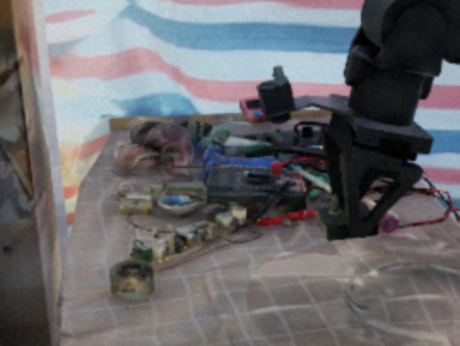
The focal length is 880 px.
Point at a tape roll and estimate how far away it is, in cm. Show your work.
Location: (130, 283)
Opposite edges: (109, 280), (153, 280)
Apparent span = 153 - 109 = 44 px
Actual span ≈ 4.2 cm
Depth = focal length * actual span / apparent span = 880 * 4.2 / 44 = 84.0 cm
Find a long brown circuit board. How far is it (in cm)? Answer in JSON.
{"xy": [161, 257], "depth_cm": 90.4}
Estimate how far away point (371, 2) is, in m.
0.713
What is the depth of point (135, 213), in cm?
103.8
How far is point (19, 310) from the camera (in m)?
1.573
